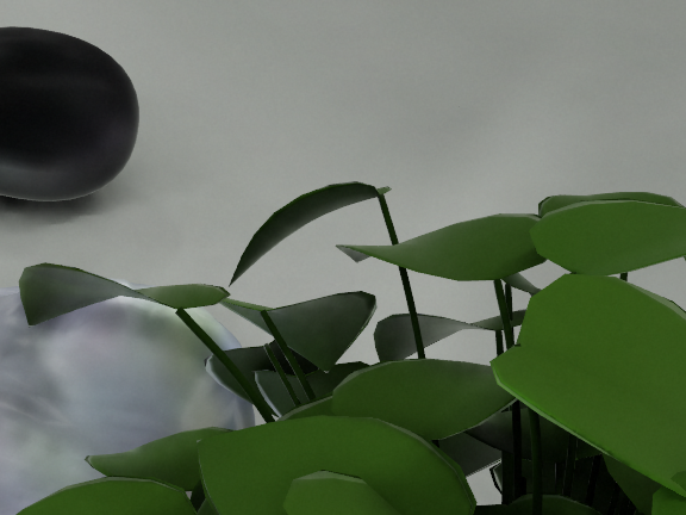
Going straight from the point at (500,141) to the green potted plant at (622,393) covers 26 inches.
The point at (391,370) is at a depth of 14 inches.
The distance from the camera to the green potted plant at (622,393) is 12 inches.
